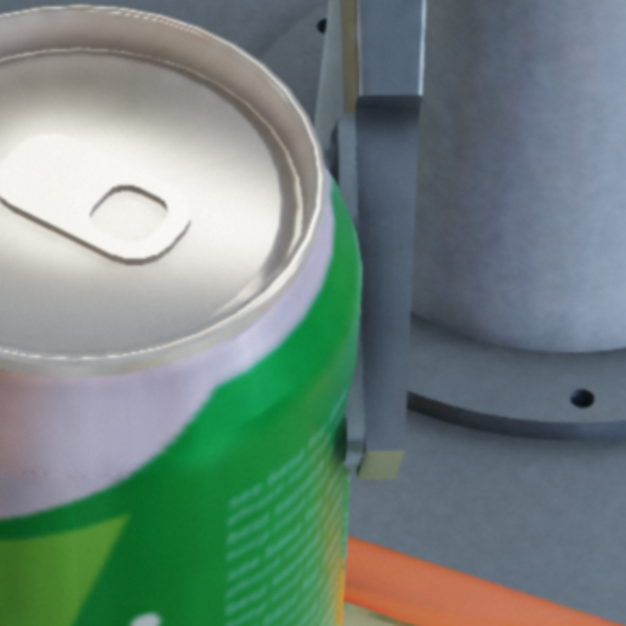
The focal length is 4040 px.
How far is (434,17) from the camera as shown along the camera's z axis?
1.38 meters

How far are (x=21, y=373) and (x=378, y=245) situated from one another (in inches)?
2.05

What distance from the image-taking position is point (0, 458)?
427 mm

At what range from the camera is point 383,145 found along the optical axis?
0.46 meters

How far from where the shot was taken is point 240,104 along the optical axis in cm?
45.2

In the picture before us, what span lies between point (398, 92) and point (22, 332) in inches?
2.20

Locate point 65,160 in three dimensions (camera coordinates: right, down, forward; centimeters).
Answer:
(-2.7, -1.7, 44.1)

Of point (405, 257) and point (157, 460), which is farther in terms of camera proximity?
point (405, 257)

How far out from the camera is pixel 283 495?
1.459ft

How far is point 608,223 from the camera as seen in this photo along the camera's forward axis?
1.43m

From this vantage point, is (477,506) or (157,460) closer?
(157,460)

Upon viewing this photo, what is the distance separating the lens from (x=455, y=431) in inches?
57.37

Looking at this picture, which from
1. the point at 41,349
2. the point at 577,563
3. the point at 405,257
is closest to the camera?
the point at 41,349

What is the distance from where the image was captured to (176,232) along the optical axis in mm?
435

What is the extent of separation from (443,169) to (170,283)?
1.00 m

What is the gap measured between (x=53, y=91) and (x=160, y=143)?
14 millimetres

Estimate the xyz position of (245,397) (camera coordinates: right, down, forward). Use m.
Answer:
(-0.007, 0.009, 0.430)

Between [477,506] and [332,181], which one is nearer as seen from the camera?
[332,181]

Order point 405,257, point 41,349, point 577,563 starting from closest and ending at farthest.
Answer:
1. point 41,349
2. point 405,257
3. point 577,563

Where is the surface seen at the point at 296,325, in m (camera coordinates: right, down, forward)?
(-0.002, 0.001, 0.434)

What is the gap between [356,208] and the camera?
1.499 ft

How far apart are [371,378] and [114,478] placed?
0.125 feet
